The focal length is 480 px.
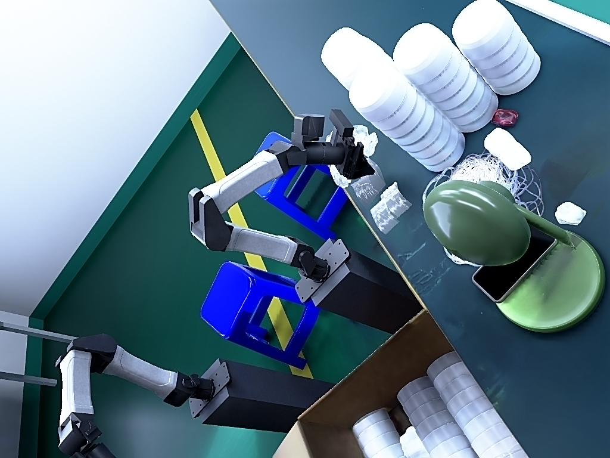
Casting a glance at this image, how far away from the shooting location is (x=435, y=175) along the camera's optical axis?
118.3 cm

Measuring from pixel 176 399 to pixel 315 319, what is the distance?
0.94 m

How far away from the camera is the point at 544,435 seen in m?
0.82

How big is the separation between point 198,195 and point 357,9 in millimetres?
992

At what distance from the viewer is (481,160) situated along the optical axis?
3.580 feet

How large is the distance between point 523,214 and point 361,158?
0.50m

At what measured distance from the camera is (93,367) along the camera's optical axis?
1.30 metres

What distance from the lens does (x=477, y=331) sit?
0.97 m

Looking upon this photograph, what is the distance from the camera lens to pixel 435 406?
1301 millimetres

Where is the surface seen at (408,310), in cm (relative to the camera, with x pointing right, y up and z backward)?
(32.0, -25.0, -149.0)

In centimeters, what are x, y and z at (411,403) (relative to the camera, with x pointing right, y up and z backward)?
(29.4, -47.9, -133.2)

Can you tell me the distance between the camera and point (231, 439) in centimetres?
244.5

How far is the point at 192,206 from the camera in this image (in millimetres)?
1085

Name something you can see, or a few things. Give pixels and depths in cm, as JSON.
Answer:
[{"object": "green desk appliance", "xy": [469, 216], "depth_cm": 74.6}]

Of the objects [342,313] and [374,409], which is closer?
[342,313]

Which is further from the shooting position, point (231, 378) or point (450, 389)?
point (231, 378)

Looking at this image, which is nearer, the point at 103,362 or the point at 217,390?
the point at 103,362

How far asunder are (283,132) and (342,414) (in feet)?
6.75
